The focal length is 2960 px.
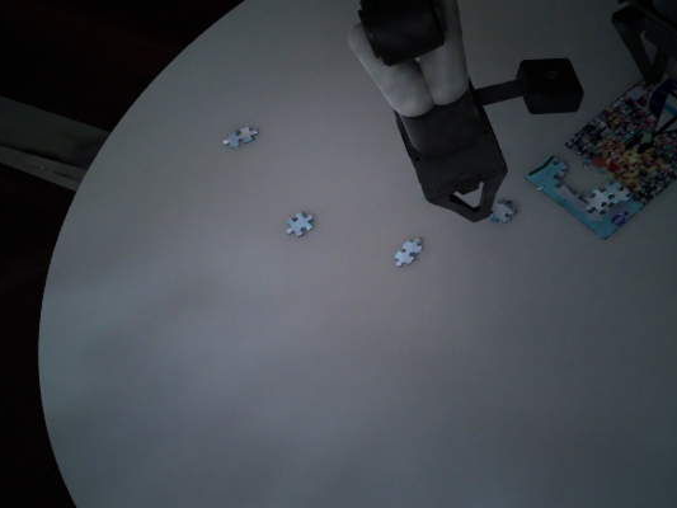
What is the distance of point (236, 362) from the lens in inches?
93.83

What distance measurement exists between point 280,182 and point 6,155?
0.60m

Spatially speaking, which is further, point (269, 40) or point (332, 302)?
point (269, 40)

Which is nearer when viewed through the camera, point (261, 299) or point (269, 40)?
point (261, 299)

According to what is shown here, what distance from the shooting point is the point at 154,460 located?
2.35 m

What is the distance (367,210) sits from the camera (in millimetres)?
2442

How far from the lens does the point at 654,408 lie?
2.25 metres

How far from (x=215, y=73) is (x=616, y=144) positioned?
380mm

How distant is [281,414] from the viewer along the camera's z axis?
7.679ft

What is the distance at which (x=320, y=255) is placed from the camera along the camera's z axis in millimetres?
2426

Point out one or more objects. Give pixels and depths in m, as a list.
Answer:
- colourful jigsaw puzzle (638, 131): 2.413 m

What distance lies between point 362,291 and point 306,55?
0.882 feet

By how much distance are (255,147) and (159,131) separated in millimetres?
95

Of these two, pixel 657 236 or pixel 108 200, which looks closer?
pixel 657 236

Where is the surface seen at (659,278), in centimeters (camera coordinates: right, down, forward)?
(25.2, 1.9, 232.2)

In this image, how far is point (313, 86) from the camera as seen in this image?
2540 mm

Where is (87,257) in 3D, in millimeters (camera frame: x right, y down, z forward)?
(-211, 3, 2492)

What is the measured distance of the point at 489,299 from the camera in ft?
7.72
